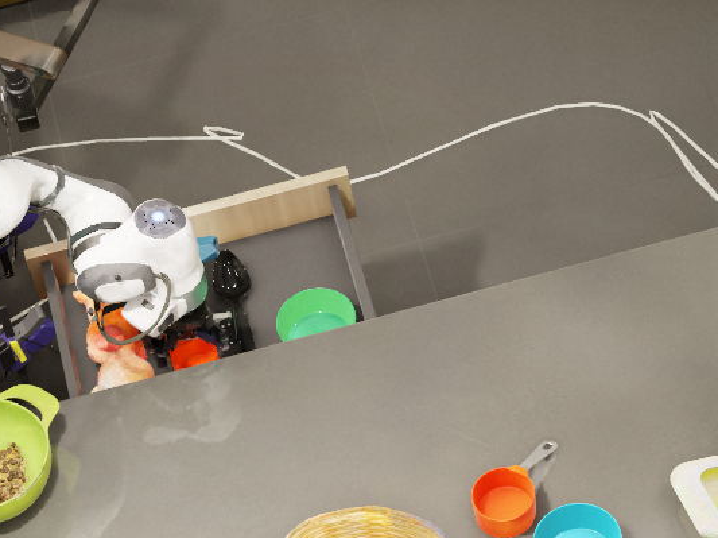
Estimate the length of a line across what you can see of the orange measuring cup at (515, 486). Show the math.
Physical span ~ 7.5 cm
Edges: (482, 475), (534, 492)
Apparent span = sqrt((534 - 482)**2 + (492 - 475)**2) = 55 px
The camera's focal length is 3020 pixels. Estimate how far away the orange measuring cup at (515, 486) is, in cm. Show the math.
Distance from the camera = focal length * physical span / apparent span = 3020 * 7.5 / 55 = 411.8 cm
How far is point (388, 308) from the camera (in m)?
5.519
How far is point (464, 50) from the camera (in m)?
5.861
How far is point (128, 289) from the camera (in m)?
4.239
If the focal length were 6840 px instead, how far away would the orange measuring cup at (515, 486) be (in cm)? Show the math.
Distance from the camera = focal length * physical span / apparent span = 6840 * 7.5 / 55 = 932.7 cm
